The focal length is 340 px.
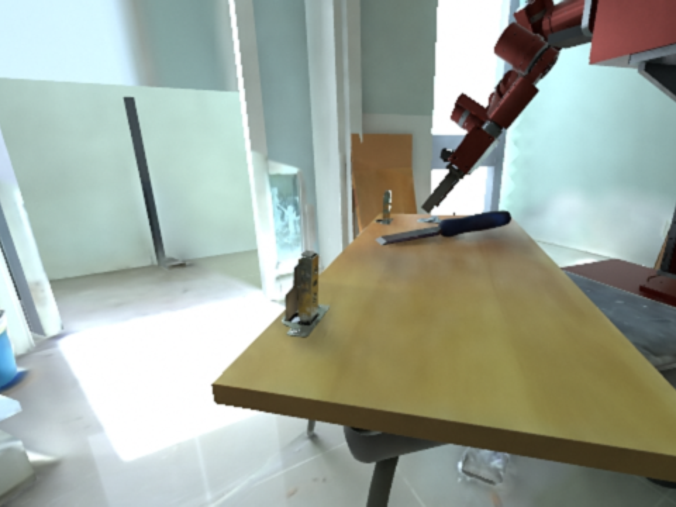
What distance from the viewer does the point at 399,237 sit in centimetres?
55.4

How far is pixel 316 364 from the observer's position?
249 mm

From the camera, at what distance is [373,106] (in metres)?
1.26

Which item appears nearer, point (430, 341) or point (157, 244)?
point (430, 341)

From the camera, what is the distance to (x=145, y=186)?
1.90 m

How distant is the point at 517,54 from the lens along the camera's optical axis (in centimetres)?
54.4

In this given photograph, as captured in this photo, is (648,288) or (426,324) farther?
(648,288)

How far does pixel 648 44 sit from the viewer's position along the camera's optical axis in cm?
55.3

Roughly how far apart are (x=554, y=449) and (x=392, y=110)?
1.31 m

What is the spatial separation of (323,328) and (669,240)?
3.067ft

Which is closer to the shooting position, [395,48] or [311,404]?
[311,404]

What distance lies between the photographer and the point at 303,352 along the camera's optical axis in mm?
264

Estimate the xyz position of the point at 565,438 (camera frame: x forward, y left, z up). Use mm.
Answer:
(171, -123, -100)

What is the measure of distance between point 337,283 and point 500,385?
0.712ft

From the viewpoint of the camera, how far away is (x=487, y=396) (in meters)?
0.20

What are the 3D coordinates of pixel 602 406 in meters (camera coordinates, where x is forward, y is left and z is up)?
(0.190, -0.160, -0.093)

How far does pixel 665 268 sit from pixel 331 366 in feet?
3.16
